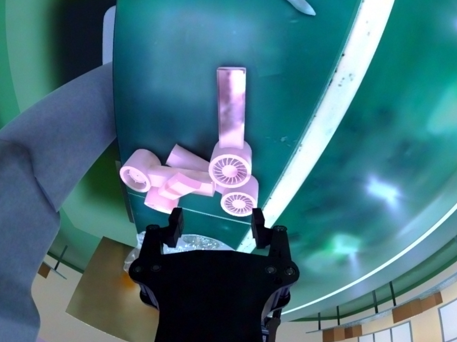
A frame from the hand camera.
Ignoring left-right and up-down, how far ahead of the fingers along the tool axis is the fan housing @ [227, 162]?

13.3 centimetres

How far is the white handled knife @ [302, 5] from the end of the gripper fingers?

24.6 centimetres

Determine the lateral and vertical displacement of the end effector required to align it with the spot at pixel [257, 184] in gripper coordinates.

6.2 centimetres to the right / 5.2 centimetres down

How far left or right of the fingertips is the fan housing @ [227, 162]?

1.0 centimetres to the right

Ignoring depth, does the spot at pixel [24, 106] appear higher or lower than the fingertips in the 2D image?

higher

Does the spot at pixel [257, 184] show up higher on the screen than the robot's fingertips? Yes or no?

yes

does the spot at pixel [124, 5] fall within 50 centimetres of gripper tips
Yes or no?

yes

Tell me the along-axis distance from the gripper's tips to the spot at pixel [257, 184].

18.0 centimetres

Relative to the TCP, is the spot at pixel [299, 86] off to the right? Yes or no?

yes

